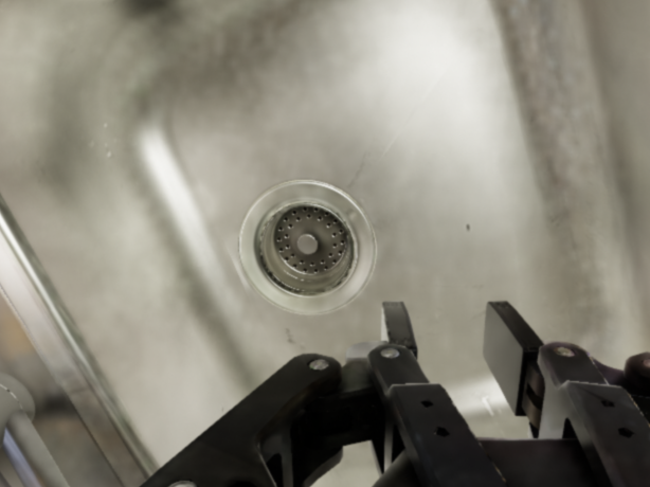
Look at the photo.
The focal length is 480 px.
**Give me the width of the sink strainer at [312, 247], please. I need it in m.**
About 0.080 m across.

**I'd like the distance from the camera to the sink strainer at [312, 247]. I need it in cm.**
42.1 cm, roughly.

